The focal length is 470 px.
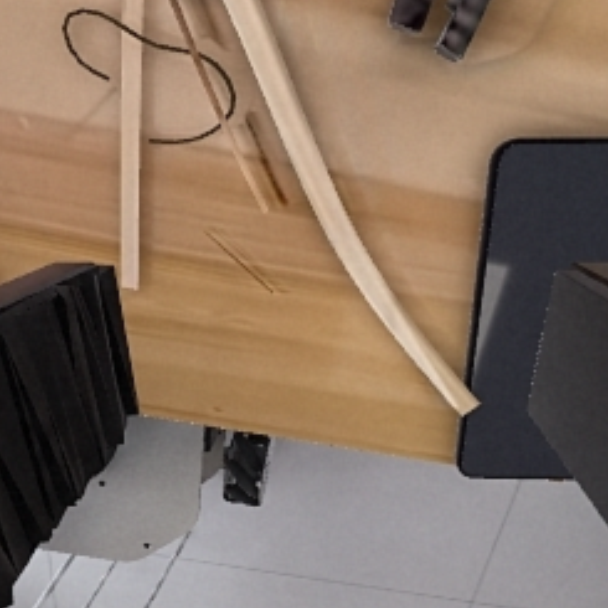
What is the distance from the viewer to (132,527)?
815 mm

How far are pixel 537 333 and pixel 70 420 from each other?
7.40 inches

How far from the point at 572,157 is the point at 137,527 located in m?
0.881

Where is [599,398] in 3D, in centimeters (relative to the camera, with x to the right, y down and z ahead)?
(4.0, 1.3, 5.9)

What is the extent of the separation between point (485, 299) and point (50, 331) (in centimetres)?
17.3

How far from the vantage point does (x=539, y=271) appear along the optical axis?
7.46 inches

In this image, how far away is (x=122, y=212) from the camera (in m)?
0.210

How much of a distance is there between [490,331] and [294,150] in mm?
111

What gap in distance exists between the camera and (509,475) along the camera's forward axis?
218 mm

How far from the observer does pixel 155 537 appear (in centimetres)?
81.7

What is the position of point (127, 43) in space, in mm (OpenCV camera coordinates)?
(-63, -93, 192)

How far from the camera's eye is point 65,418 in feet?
0.210

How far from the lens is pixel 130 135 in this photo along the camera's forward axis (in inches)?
7.89

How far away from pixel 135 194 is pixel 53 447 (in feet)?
0.534

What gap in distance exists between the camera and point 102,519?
817 mm

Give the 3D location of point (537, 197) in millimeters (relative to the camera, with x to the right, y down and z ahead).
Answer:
(92, -39, 182)

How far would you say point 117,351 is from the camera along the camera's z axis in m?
0.080
